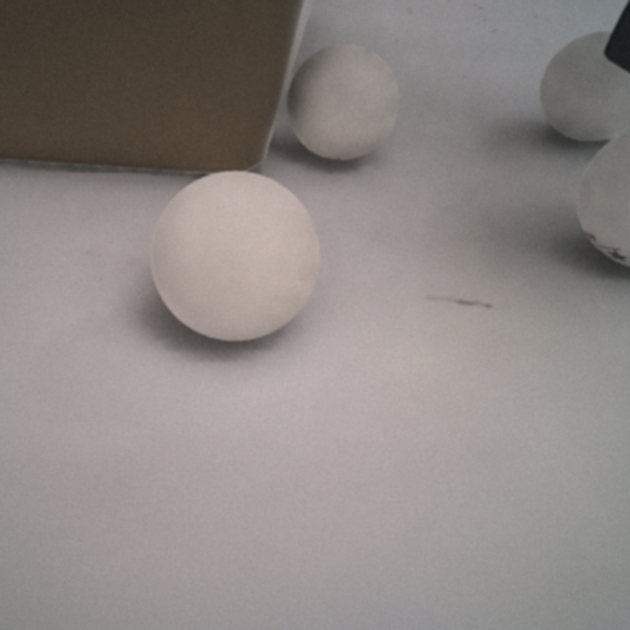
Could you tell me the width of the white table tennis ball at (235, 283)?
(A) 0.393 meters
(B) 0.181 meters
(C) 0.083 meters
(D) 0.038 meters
(D) 0.038 meters
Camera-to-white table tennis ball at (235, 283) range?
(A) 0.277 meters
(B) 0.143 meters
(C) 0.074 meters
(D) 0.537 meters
(B) 0.143 meters
